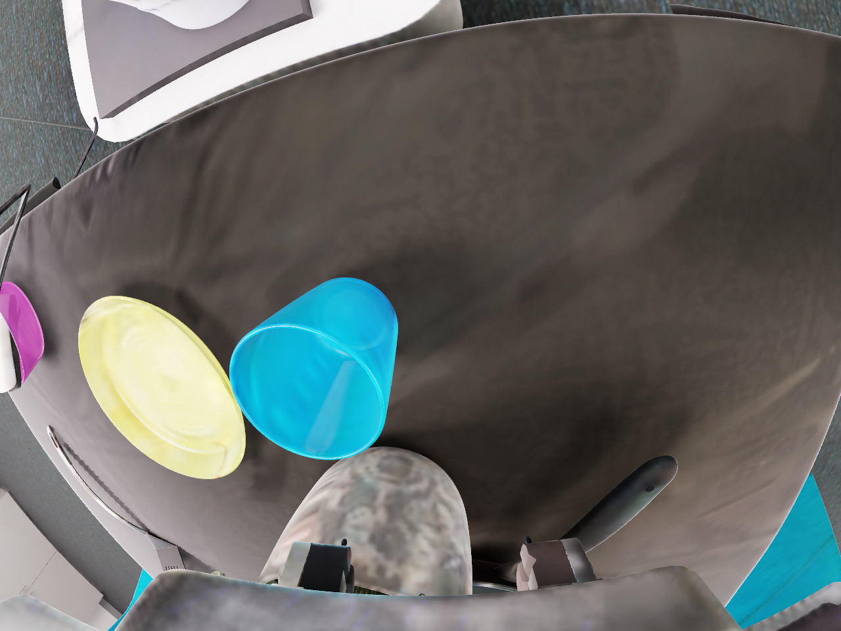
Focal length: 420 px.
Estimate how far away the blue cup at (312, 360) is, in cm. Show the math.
Physical span ≈ 8.8 cm
Endpoints: (299, 454), (323, 282)
Span in pixels = √((323 - 299)² + (454 - 282)²) = 174 px
Depth = focal length × physical span / span in pixels = 420 × 8.8 / 174 = 21.2 cm
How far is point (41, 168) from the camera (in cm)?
84.5
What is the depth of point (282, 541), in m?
0.212
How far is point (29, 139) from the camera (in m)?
0.806
